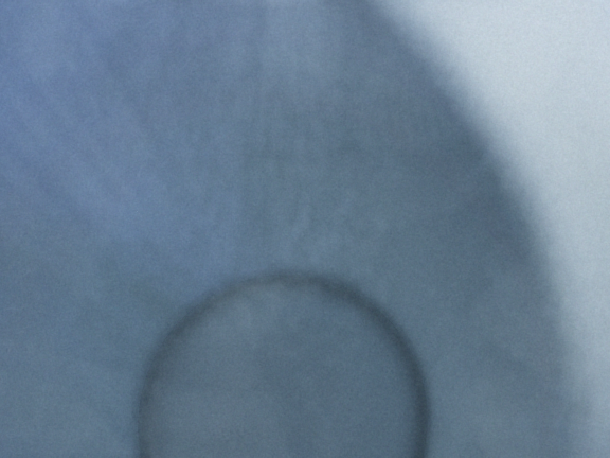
From where the picture was taken, the point at 444,337 is about 12.0 centimeters away.
The real-world distance between the point at 444,337 and the point at 473,355 is approximately 1.3 centimeters.
Looking through the camera, the point at 473,355 is about 10.8 centimeters away.
In camera coordinates, the point at 482,441 has a depth of 10.3 centimeters.
The camera sees the point at 56,157 at a depth of 9.0 centimeters.
The vector from the point at 63,385 to the point at 56,157 has a length of 3.9 centimeters.
The distance from the camera to the point at 63,385 is 11.2 centimeters.
Measured from the camera, the point at 347,349 is 14.3 centimeters away.
